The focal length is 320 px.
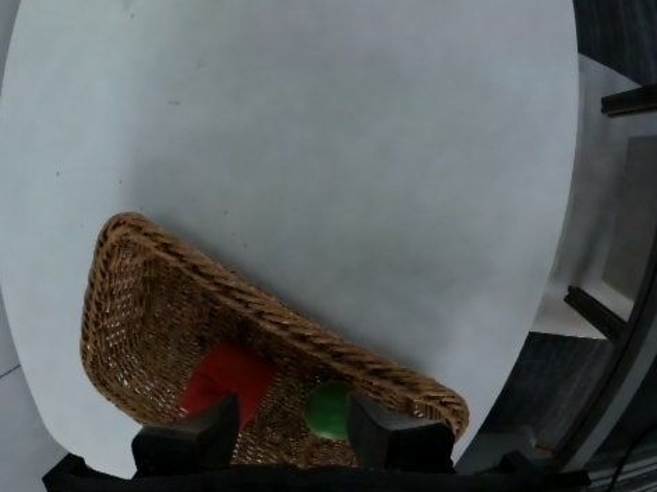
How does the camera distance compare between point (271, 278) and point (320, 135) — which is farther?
point (271, 278)

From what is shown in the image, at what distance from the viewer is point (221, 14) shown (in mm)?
192

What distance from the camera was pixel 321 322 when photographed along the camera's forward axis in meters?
0.24

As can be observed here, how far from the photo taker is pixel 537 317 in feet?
1.60

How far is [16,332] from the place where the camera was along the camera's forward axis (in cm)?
34.1

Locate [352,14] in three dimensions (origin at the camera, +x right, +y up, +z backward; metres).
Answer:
(0.022, 0.162, -0.183)

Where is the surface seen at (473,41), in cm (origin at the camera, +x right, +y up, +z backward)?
(10.8, 14.1, -17.7)

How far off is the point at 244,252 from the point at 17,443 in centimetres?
69.0

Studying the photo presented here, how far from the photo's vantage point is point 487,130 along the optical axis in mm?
192

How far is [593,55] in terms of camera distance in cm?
71.1

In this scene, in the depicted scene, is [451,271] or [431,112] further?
[451,271]

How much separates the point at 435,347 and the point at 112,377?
284mm

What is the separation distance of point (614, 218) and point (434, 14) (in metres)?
0.53

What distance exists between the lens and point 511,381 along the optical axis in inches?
40.90

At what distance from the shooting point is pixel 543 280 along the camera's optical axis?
211mm

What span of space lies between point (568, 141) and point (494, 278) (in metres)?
0.12

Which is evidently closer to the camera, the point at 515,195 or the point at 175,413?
the point at 515,195
